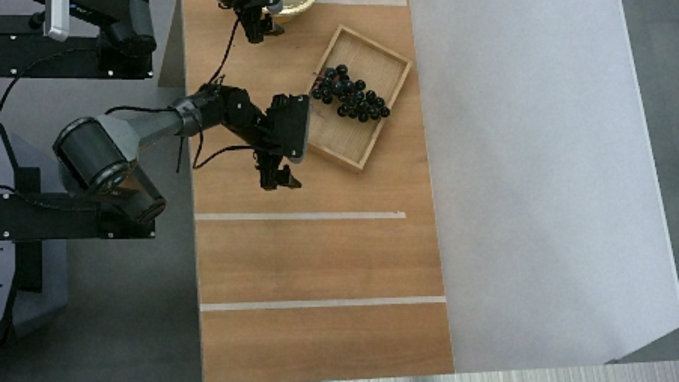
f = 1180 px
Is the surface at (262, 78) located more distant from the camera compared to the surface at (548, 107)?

yes

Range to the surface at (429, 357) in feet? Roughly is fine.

7

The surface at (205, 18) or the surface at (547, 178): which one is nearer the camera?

surface at (547, 178)

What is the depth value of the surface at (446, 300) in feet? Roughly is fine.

7

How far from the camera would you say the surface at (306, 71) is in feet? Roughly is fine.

7

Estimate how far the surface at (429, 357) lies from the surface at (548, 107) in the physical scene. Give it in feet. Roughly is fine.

2

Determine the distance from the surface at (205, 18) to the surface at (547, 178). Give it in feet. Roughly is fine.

3

